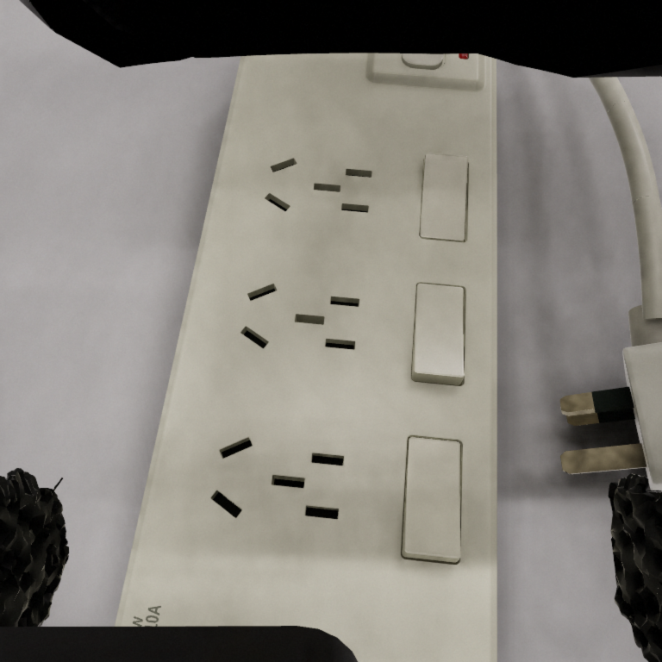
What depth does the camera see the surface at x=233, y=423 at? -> About 15.2 centimeters from the camera.
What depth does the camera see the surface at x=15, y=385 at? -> About 18.4 centimeters from the camera.
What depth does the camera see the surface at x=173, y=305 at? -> About 19.5 centimeters from the camera.
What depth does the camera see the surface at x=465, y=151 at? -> About 18.6 centimeters from the camera.
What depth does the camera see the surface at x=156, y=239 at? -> About 20.5 centimeters from the camera.
